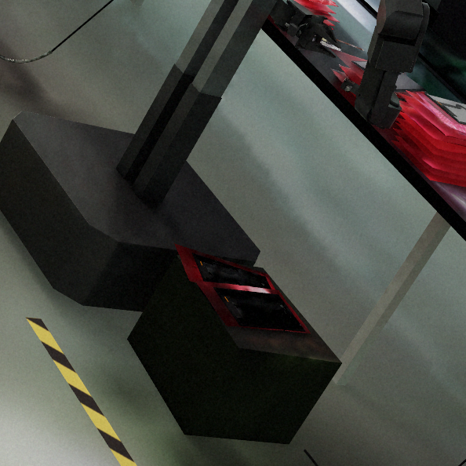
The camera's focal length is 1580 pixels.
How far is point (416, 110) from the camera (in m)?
3.982
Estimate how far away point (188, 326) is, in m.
3.951
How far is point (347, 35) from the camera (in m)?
4.673
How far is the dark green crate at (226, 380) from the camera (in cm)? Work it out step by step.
Real size ≈ 50.3 cm
Edges: (149, 302), (312, 409)
Size in pixels = sqrt((312 - 149)^2 + (409 - 302)^2) = 195 px
Distance = focal length * real size / size in pixels = 1580 * 50.3 / 195 = 407.6 cm
